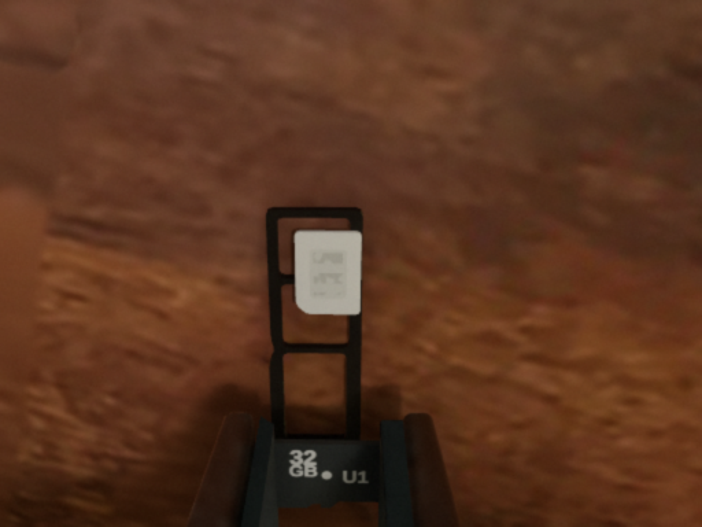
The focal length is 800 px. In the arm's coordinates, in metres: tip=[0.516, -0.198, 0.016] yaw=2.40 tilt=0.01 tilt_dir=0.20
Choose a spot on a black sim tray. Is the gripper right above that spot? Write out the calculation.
Black sim tray: pixel (277, 387)
Spot straight below the gripper: (331, 418)
Error right in the picture ≈ -0.008 m
Error up in the picture ≈ 0.007 m
Picture right, in the arm's axes = (cos(yaw), sin(yaw)) = (cos(2.40), sin(2.40)) = (-0.737, 0.675)
Picture up, in the arm's axes = (-sin(yaw), cos(yaw)) = (-0.675, -0.737)
Move = error right * picture right + error up * picture up = -0.008 * (-0.737, 0.675) + 0.007 * (-0.675, -0.737) = (0.001, -0.011) m
Goal = tip + move = (0.516, -0.198) + (0.001, -0.011) = (0.517, -0.209) m
Distance to move = sqrt(0.001^2 + (-0.011)^2) = 0.011 m
Lined up (within 0.02 m)? 0.011 < 0.02, so yes
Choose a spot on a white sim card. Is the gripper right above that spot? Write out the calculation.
White sim card: pixel (325, 268)
Spot straight below the gripper: (331, 418)
Error right in the picture ≈ -0.001 m
Error up in the picture ≈ 0.028 m
Picture right, in the arm's axes = (cos(yaw), sin(yaw)) = (cos(2.40), sin(2.40)) = (-0.737, 0.675)
Picture up, in the arm's axes = (-sin(yaw), cos(yaw)) = (-0.675, -0.737)
Move = error right * picture right + error up * picture up = -0.001 * (-0.737, 0.675) + 0.028 * (-0.675, -0.737) = (-0.018, -0.021) m
Goal = tip + move = (0.516, -0.198) + (-0.018, -0.021) = (0.498, -0.219) m
Distance to move = sqrt((-0.018)^2 + (-0.021)^2) = 0.028 m
Lined up (within 0.02 m)? 0.028 >= 0.02, so no
